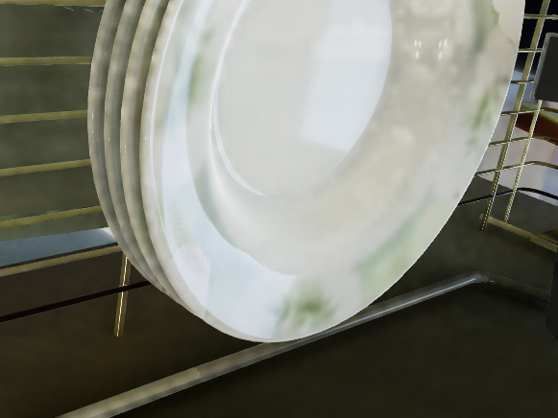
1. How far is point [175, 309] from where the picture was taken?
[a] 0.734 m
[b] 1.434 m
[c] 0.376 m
[c] 0.376 m
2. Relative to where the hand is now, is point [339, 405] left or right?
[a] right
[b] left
[a] right
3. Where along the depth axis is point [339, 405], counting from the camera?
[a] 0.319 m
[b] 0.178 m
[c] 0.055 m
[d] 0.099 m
[a] 0.319 m
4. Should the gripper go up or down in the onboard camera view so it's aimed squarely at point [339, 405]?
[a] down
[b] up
[a] down
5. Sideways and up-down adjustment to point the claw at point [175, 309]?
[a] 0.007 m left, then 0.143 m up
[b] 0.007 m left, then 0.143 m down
[b] 0.007 m left, then 0.143 m down
